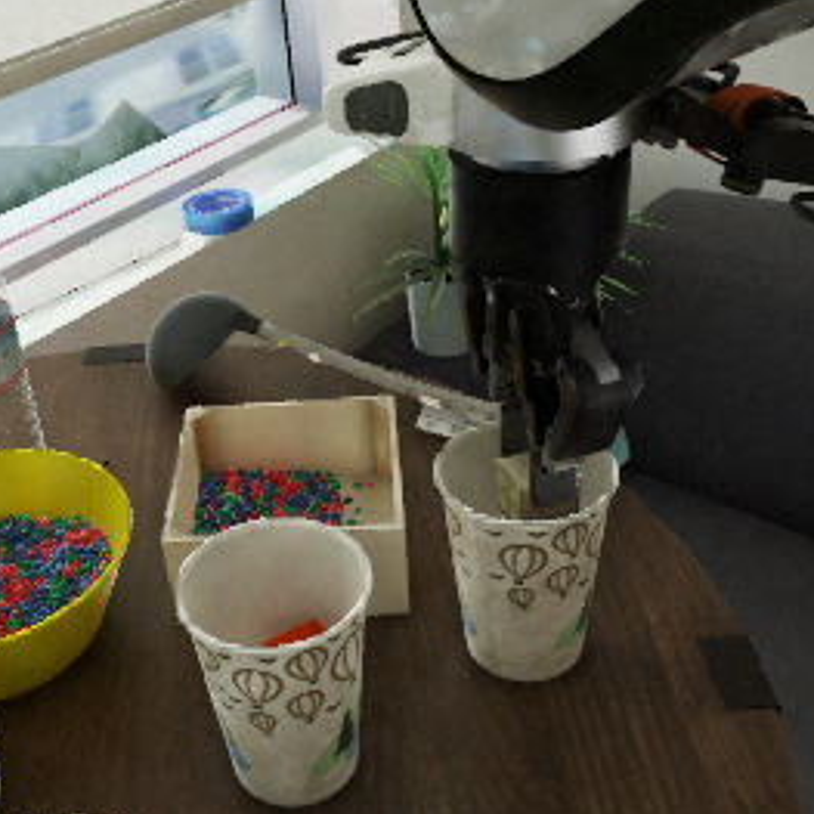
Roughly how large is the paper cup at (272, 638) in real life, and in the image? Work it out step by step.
Real size ≈ 13.3 cm
Edge pixels: (272, 517), (272, 803)
Apparent size = 803 − 517 = 286 px
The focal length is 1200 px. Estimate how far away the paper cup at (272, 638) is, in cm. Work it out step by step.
Depth = focal length × real size / apparent size = 1200 × 13.3 / 286 = 55.8 cm
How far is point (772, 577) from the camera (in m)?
1.56
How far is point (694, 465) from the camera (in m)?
1.69
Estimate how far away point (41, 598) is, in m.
0.67
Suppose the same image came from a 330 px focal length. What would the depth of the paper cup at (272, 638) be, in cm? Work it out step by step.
Depth = focal length × real size / apparent size = 330 × 13.3 / 286 = 15.3 cm
